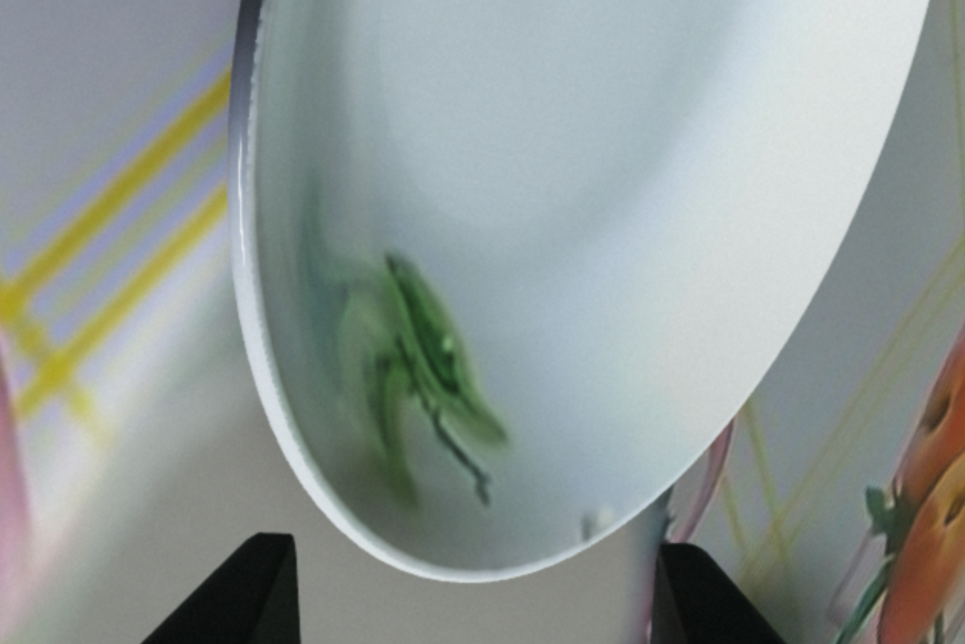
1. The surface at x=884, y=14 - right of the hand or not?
Yes.
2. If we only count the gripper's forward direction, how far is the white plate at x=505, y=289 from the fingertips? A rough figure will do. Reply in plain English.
Along where the gripper points, the separation between its tips and the white plate at x=505, y=289 is 0.11 m.
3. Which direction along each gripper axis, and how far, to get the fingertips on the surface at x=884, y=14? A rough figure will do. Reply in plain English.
In the tool frame, the offset from the fingertips to the surface at x=884, y=14 is 0.07 m right, 0.02 m down and 0.17 m forward.
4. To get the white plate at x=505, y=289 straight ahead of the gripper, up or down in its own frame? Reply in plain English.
In gripper coordinates, pointing straight at the white plate at x=505, y=289 requires the gripper to move down.
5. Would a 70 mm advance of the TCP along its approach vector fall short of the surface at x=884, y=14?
Yes.
